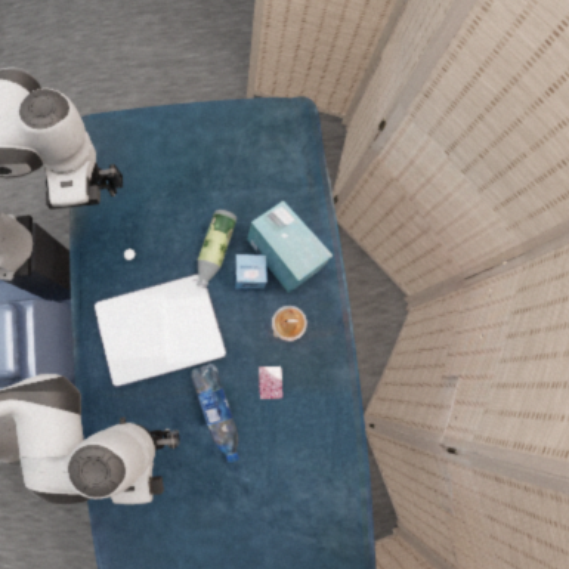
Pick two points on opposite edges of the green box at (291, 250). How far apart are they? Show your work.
Physical span: about 17.8 cm
Edge pixels: (262, 214), (311, 275)
Span in pixels = sqrt((311 - 262)^2 + (275 - 214)^2) = 78 px
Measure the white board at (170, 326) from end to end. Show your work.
Physical span: about 30.2 cm
Edge pixels: (102, 345), (215, 314)
Span in pixels = sqrt((215 - 102)^2 + (345 - 314)^2) = 117 px
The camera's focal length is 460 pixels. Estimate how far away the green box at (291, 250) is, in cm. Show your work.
Distance from the camera = focal length * physical span / span in pixels = 460 * 17.8 / 78 = 105.0 cm
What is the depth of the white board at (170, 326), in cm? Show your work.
Distance from the camera = focal length * physical span / span in pixels = 460 * 30.2 / 117 = 118.7 cm
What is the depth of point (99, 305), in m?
1.147
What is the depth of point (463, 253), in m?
1.323
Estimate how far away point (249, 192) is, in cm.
122.4
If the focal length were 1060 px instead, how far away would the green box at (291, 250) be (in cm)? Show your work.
Distance from the camera = focal length * physical span / span in pixels = 1060 * 17.8 / 78 = 241.9 cm
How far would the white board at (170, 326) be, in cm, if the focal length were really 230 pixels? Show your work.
Distance from the camera = focal length * physical span / span in pixels = 230 * 30.2 / 117 = 59.4 cm
